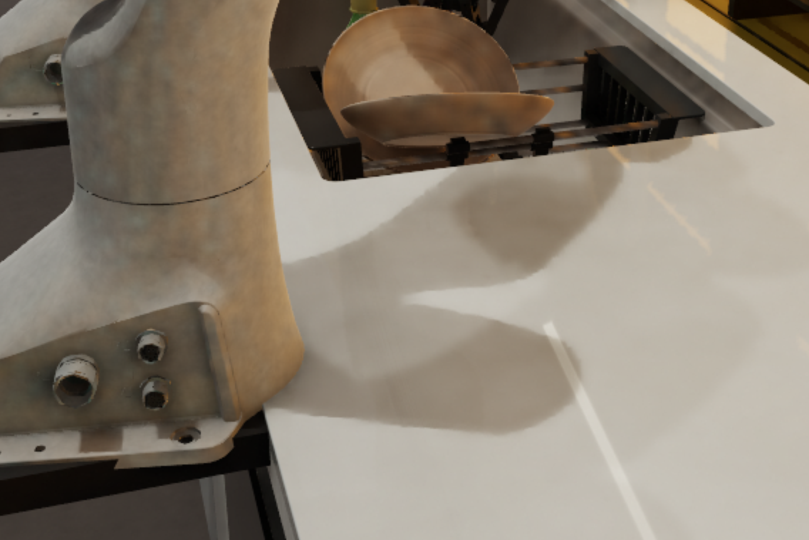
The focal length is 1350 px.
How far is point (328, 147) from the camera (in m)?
1.171
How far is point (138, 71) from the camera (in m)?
0.694
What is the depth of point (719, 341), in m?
0.846
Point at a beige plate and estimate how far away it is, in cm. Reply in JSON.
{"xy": [455, 114], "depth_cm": 116.9}
